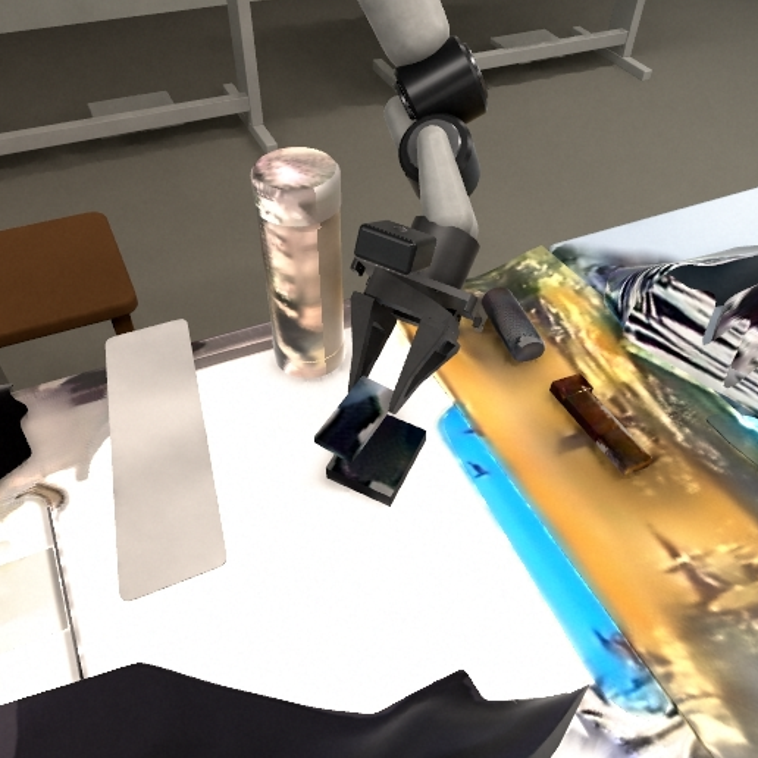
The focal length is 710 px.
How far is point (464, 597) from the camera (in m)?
0.505
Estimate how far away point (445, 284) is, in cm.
53.1
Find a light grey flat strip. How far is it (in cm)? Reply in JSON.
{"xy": [168, 533], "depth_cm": 52.9}
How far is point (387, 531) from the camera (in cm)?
54.0
